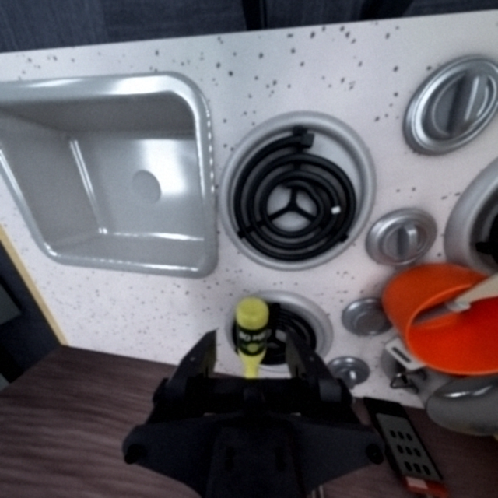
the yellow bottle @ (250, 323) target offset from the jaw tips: left: 0mm, then up: 7mm, then forward: 22mm
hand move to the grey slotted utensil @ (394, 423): right: 178mm, then down: 142mm, then forward: 68mm
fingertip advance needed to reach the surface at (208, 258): 55mm
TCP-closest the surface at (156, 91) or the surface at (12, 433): the surface at (156, 91)
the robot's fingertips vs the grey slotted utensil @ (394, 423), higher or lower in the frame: higher
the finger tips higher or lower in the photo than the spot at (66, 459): higher
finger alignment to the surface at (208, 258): left: 48mm, then up: 64mm
